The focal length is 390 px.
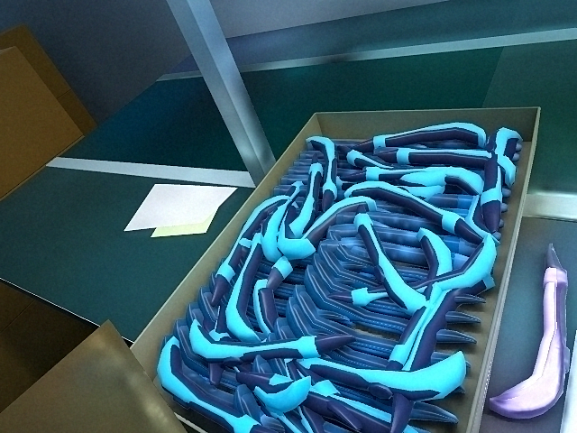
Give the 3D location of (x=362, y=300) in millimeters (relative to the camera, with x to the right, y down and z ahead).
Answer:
(83, 94, 438)

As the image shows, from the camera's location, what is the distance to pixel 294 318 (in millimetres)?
438

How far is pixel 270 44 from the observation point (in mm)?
1301

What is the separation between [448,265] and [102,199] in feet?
2.44

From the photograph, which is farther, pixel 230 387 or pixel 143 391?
pixel 230 387

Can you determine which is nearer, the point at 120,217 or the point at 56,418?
the point at 56,418

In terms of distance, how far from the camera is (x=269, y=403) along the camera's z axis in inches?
14.83

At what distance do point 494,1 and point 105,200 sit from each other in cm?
104.8

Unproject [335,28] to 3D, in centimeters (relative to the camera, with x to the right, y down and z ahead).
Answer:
(14.5, -57.7, 121.1)

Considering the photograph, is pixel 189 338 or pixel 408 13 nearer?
pixel 189 338

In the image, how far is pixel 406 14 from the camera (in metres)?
1.11

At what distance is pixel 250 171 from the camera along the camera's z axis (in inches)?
26.51

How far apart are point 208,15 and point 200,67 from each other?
0.224 ft

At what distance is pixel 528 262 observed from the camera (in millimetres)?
439

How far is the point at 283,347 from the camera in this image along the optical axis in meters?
0.41

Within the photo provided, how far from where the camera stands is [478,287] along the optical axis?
16.04 inches

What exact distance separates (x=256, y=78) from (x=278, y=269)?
2.584 feet

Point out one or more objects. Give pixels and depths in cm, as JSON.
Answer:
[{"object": "handle", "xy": [456, 221], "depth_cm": 44.9}]
